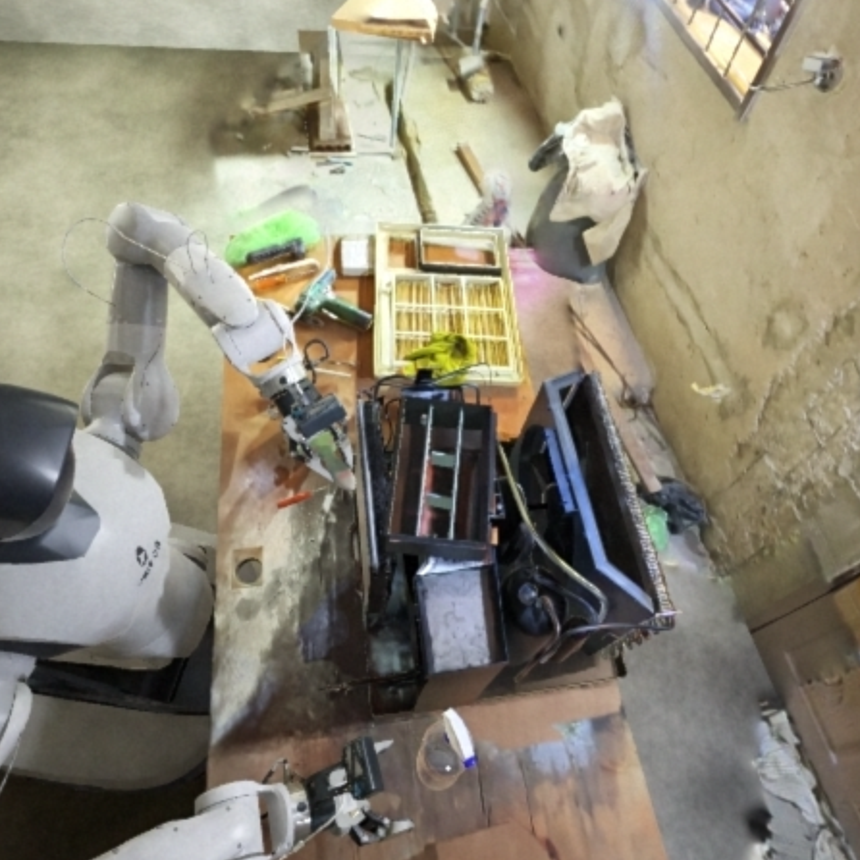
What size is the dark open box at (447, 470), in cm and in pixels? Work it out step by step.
Real span ≈ 24.9 cm
Edges: (438, 556), (456, 401)
Apparent span = √((456 − 438)² + (556 − 401)²) = 156 px
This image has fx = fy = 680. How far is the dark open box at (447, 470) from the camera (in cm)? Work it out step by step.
Depth = focal length × real span ÷ apparent span = 680 × 24.9 ÷ 156 = 108.5 cm
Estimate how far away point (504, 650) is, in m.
0.983
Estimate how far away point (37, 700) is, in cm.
150.1
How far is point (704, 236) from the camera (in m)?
2.222
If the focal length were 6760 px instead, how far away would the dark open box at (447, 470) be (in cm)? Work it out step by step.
Depth = focal length × real span ÷ apparent span = 6760 × 24.9 ÷ 156 = 1079.0 cm
